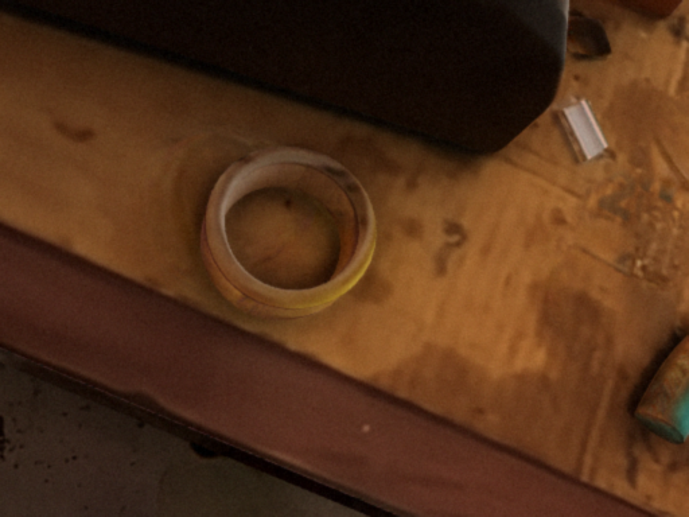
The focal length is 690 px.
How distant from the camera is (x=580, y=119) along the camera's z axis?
0.23 metres

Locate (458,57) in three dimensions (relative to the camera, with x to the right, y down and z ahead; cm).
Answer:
(2.9, -5.2, 17.6)

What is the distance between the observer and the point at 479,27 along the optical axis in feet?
0.54

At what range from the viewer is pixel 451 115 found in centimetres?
20.3

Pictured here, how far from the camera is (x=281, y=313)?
182 millimetres

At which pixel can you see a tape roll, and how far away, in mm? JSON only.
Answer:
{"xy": [242, 287], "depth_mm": 175}

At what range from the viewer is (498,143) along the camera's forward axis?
8.38 inches

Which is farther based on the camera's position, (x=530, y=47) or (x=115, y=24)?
(x=115, y=24)

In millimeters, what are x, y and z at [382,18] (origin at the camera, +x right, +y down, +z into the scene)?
(9, -59, 168)

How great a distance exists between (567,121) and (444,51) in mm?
77

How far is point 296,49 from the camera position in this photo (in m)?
0.19

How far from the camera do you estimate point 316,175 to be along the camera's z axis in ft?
0.63

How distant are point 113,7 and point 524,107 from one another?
0.381 ft

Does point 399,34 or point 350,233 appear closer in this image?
point 399,34

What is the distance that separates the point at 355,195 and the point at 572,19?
4.60 inches

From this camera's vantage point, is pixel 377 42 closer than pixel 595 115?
Yes

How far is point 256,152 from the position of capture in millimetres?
185
